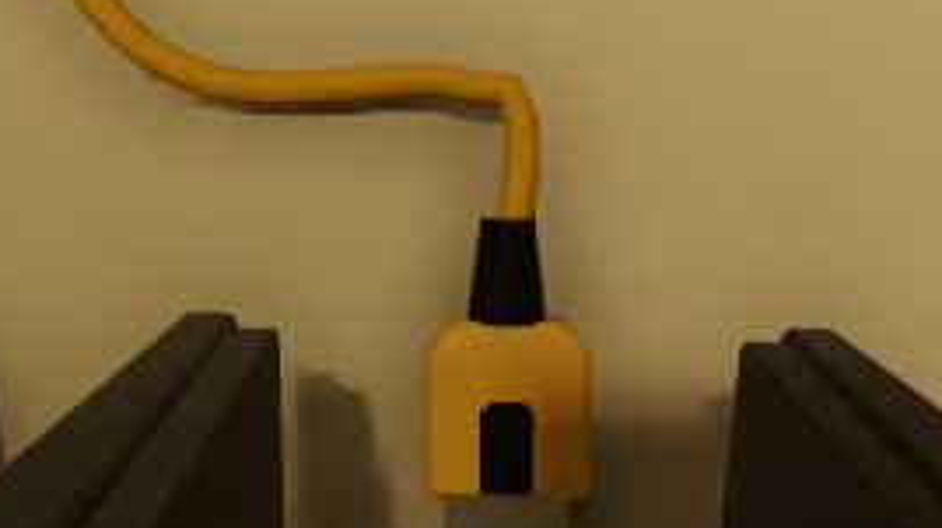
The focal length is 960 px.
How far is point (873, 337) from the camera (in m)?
0.096
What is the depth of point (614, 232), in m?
0.095
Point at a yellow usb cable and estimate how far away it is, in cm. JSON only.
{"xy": [239, 92], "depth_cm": 9.0}
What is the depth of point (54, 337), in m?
0.097
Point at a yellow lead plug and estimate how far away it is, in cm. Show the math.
Position in the image: (516, 431)
Edges: (423, 416), (588, 416)
Size in the image = 588 - 423 = 165 px
True size ≈ 1.6 cm
Distance = focal length * true size / size in the image = 960 * 1.6 / 165 = 9.3 cm
